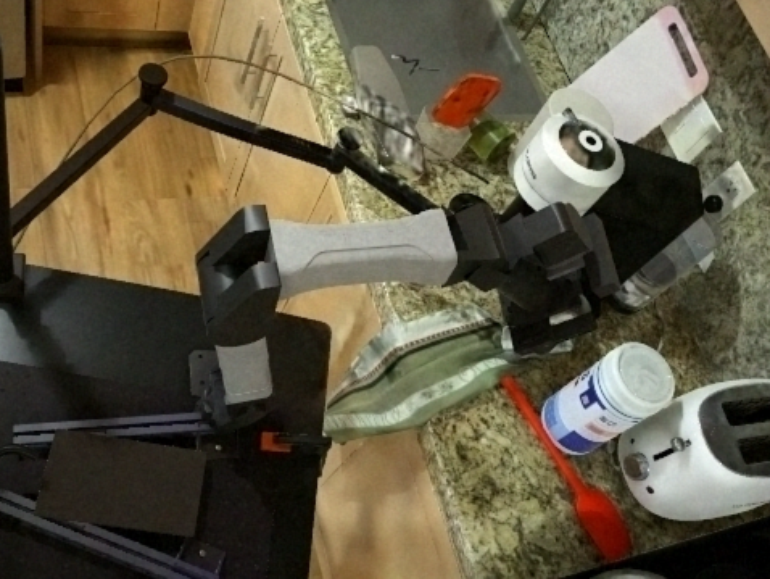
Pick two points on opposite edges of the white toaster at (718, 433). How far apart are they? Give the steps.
Actual span: about 20.5 cm
Edge pixels: (700, 388), (748, 509)
Span in the image = sqrt((748 - 700)^2 + (509 - 388)^2) = 130 px
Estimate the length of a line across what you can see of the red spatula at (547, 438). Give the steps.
Actual span: about 32.5 cm
Edge pixels: (505, 376), (624, 554)
Span in the image = sqrt((624 - 505)^2 + (554 - 376)^2) = 214 px
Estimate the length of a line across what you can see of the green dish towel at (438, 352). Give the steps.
Actual span: about 15.7 cm
Edge pixels: (420, 316), (464, 401)
Span in the image = sqrt((464 - 420)^2 + (401 - 316)^2) = 96 px
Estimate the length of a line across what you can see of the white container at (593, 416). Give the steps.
Actual span: about 10.6 cm
Edge pixels: (589, 367), (625, 430)
Span in the image = sqrt((625 - 589)^2 + (430 - 367)^2) = 73 px
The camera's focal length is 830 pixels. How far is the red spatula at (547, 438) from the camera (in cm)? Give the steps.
Depth = focal length * actual span / span in the image = 830 * 32.5 / 214 = 126.1 cm
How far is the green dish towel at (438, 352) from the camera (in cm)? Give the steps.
Depth = focal length * actual span / span in the image = 830 * 15.7 / 96 = 135.7 cm
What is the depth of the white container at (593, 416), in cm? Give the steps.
Depth = focal length * actual span / span in the image = 830 * 10.6 / 73 = 120.5 cm
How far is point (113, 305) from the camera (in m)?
1.179
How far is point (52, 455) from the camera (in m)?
1.015
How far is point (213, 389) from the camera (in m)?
1.081
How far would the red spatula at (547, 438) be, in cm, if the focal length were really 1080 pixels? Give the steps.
Depth = focal length * actual span / span in the image = 1080 * 32.5 / 214 = 164.0 cm
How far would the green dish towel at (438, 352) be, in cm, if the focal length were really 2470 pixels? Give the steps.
Depth = focal length * actual span / span in the image = 2470 * 15.7 / 96 = 403.9 cm
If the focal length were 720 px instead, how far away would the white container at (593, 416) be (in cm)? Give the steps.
Depth = focal length * actual span / span in the image = 720 * 10.6 / 73 = 104.5 cm
